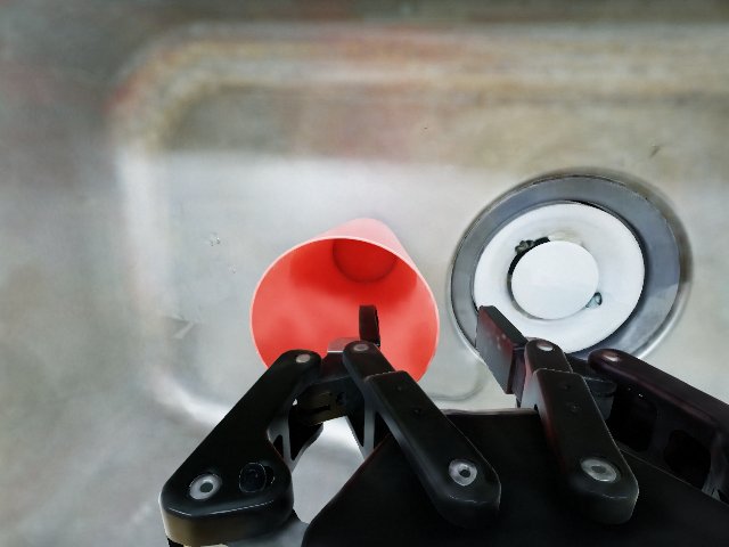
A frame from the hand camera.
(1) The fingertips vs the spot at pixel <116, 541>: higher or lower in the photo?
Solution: higher
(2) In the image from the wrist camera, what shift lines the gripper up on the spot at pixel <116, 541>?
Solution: left 202 millimeters, then down 185 millimeters
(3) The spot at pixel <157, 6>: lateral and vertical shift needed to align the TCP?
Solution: left 151 millimeters, then up 163 millimeters
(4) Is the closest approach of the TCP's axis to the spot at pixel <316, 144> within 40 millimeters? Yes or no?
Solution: no
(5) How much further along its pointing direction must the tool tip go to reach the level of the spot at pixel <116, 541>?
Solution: 40 millimeters
